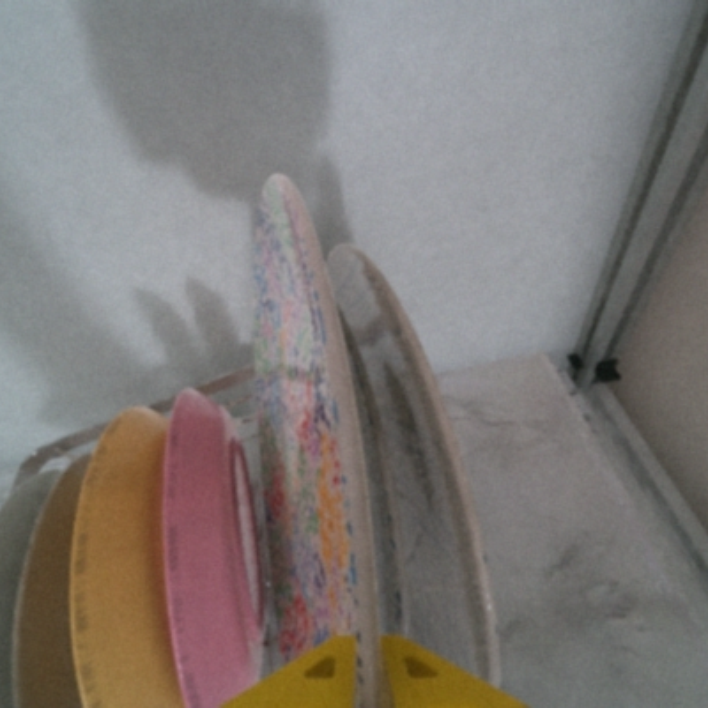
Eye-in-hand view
What's the fingertip-to-target distance if the target is the pink plate at (207, 530)? Tell me briefly.
Answer: Estimated at 110 mm.
